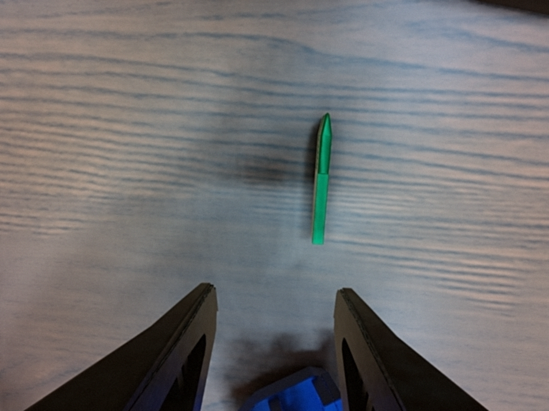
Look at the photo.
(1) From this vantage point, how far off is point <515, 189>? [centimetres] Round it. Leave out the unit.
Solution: 14
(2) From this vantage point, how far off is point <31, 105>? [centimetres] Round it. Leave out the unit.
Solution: 15
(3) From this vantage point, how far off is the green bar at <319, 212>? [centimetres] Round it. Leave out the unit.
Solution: 12
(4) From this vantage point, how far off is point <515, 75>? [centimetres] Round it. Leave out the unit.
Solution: 13
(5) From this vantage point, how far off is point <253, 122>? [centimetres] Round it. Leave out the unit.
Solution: 14
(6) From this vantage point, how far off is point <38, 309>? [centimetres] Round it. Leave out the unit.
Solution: 17
